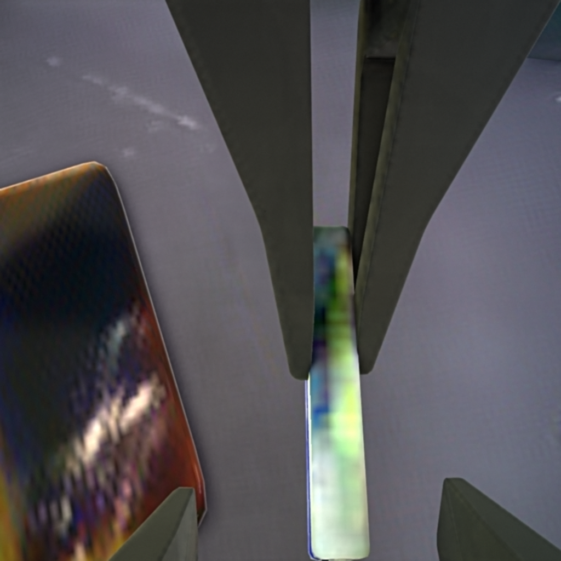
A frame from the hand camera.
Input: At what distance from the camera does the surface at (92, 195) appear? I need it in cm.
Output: 25.8
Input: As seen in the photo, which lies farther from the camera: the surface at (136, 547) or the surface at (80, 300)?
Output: surface at (80, 300)
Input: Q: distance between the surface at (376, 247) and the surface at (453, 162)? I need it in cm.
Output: 1.8
